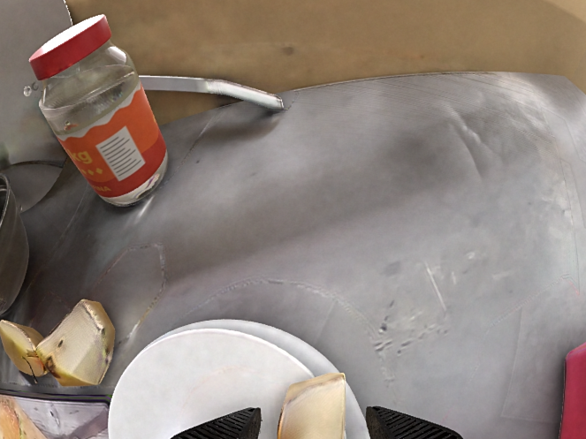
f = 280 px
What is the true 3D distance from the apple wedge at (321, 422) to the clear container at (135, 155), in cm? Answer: 24.7
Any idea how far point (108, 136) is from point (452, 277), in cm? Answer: 31.0
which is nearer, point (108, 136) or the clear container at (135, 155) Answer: point (108, 136)
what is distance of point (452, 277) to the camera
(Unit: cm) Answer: 20.9
